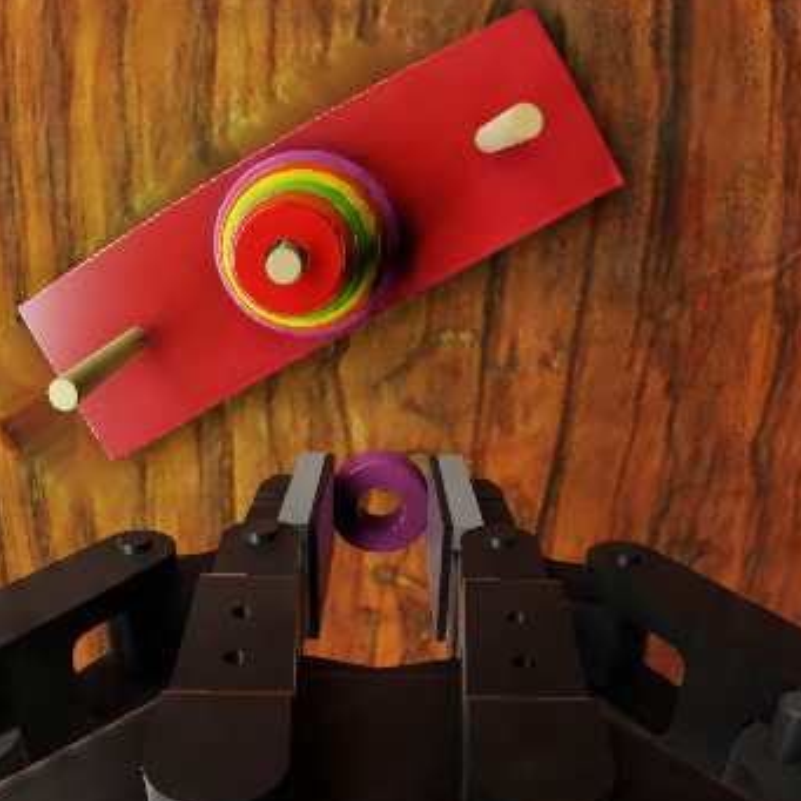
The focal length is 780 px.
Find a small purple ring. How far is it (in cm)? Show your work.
Position in the image: (367, 475)
Edge pixels: (380, 449), (380, 553)
Apparent size = 553 - 449 = 104 px
Actual size ≈ 2.2 cm
Distance from the camera = focal length · actual size / apparent size = 780 · 2.2 / 104 = 16.5 cm
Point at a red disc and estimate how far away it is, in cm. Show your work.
Position in the image: (322, 247)
Edge pixels: (232, 258), (344, 258)
Apparent size = 344 - 232 = 112 px
Actual size ≈ 2.5 cm
Distance from the camera = focal length · actual size / apparent size = 780 · 2.5 / 112 = 17.4 cm
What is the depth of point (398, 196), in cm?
21.5
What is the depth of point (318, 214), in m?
0.166
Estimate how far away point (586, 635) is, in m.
0.106
